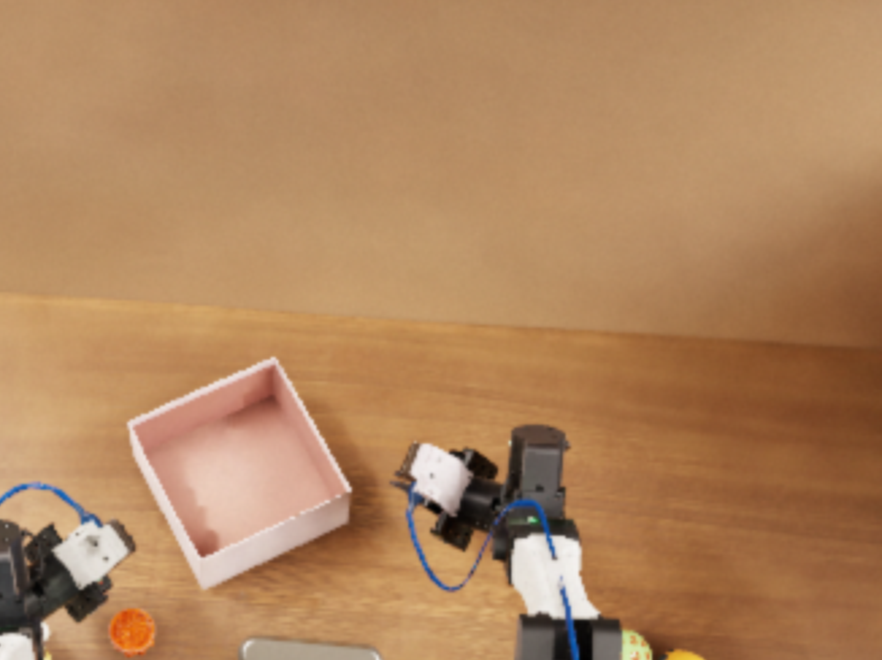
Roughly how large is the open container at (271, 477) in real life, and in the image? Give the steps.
Real span: about 20.9 cm
Edge pixels: (200, 389), (281, 551)
Span in pixels = sqrt((281 - 200)^2 + (551 - 389)^2) = 181 px
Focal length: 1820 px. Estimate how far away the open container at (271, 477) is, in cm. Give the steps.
Depth = focal length * real span / span in pixels = 1820 * 20.9 / 181 = 210.2 cm
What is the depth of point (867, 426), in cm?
218.1
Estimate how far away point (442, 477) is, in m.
1.929
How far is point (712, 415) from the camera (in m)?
2.189
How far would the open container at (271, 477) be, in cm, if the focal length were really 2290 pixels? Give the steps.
Depth = focal length * real span / span in pixels = 2290 * 20.9 / 181 = 264.4 cm
